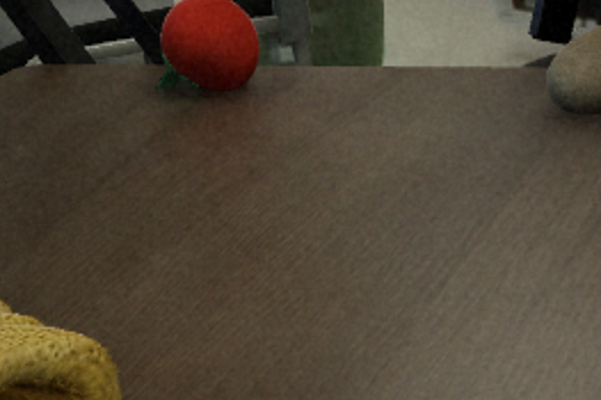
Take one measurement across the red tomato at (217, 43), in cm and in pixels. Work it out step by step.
Real size ≈ 5.4 cm
Edge pixels: (160, 38), (260, 47)
Size in the image = √((260 - 160)² + (47 - 38)²) = 100 px
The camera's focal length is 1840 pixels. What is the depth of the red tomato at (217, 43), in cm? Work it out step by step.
Distance from the camera = focal length × real size / size in the image = 1840 × 5.4 / 100 = 99.4 cm
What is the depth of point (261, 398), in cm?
60.3
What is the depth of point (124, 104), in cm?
99.4
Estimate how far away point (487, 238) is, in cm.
72.7
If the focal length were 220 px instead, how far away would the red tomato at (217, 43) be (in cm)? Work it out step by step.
Distance from the camera = focal length × real size / size in the image = 220 × 5.4 / 100 = 11.9 cm
